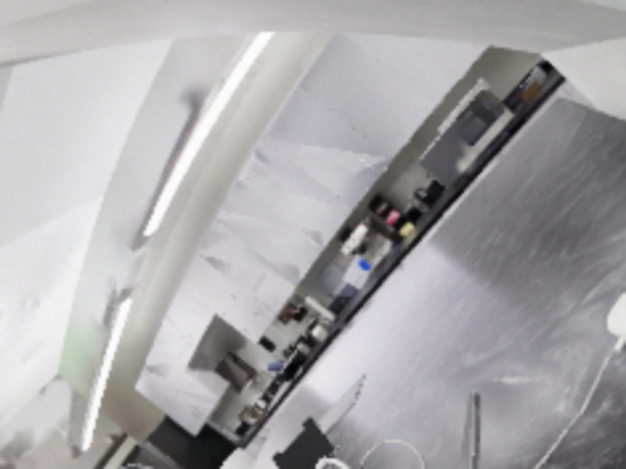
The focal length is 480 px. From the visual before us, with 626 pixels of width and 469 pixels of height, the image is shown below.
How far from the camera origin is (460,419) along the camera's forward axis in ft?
1.665

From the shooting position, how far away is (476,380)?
21.38 inches

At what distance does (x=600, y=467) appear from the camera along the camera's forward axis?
0.837 ft

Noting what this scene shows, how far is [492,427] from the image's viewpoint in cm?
43.0

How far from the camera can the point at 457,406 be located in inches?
21.22

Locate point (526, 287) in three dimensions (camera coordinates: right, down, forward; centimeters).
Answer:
(28.4, 6.9, 59.5)

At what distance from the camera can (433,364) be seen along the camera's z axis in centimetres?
72.5

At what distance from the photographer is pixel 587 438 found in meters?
0.289

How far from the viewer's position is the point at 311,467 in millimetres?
943

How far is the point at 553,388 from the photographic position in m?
0.379
